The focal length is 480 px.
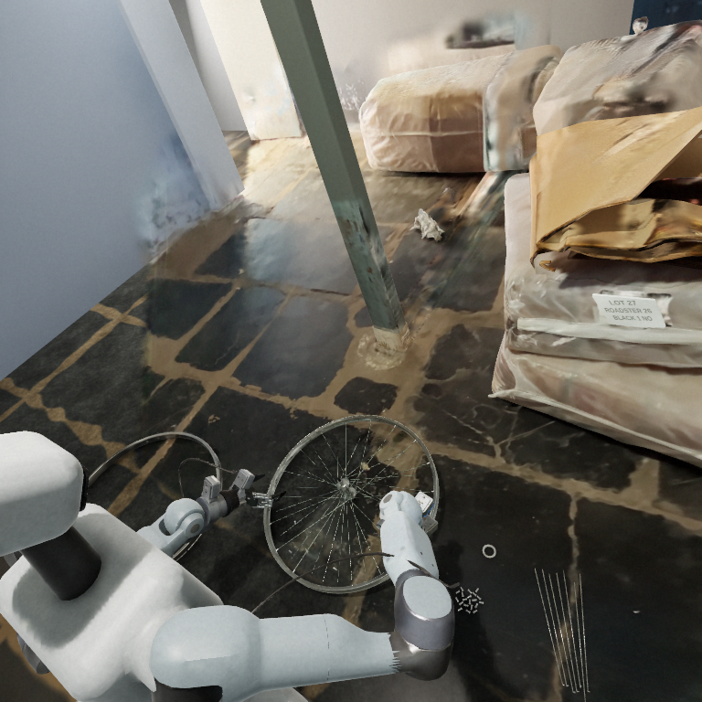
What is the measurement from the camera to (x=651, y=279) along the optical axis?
49.22 inches

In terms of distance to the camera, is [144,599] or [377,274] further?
[377,274]

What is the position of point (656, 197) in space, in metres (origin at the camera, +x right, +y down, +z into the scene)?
(0.786, -0.393, 1.238)

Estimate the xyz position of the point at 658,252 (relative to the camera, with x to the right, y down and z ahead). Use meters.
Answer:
(0.739, -0.236, 1.157)

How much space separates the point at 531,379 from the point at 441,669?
3.370ft

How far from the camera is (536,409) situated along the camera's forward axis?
1.660 m

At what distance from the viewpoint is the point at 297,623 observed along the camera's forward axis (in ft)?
2.307

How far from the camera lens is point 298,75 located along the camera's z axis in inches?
49.92

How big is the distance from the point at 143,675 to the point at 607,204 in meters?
1.261

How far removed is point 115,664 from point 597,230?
1321 mm

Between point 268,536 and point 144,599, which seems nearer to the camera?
point 144,599

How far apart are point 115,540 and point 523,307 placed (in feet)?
3.872

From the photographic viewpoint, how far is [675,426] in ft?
4.336

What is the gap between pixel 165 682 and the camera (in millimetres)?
618

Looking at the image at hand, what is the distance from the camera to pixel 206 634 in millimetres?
645

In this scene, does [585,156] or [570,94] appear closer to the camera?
[585,156]

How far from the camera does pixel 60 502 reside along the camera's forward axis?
1.971ft
